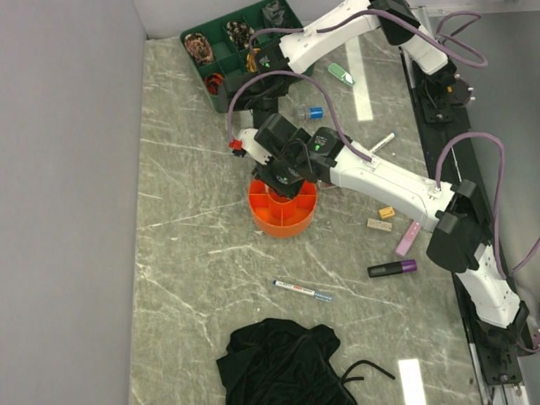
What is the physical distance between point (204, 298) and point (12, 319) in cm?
47.7

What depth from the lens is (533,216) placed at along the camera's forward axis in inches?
42.09

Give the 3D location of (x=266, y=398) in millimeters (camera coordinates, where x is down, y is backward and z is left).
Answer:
(367, -869, 6)

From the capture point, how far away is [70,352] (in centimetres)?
72.5

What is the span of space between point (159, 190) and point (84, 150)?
0.305 meters

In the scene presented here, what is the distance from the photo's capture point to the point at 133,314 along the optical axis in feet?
3.307

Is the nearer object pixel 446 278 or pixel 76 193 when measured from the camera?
pixel 76 193

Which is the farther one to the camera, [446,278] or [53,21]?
[446,278]

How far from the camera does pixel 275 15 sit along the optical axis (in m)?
1.243

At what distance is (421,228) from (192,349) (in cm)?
57.7

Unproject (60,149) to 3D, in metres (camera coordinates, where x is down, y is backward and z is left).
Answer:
(-0.085, -0.741, 0.335)

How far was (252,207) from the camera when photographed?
1061 millimetres

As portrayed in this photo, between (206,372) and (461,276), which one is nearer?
(461,276)

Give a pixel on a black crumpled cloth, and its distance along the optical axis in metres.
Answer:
(264,371), 0.921 metres

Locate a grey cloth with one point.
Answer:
(280,12)

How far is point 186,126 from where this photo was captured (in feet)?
3.916

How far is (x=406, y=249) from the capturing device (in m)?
1.033

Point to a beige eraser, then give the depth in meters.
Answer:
[380, 226], 1.061 meters

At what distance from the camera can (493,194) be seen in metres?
1.093

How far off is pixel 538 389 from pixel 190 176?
34.42 inches
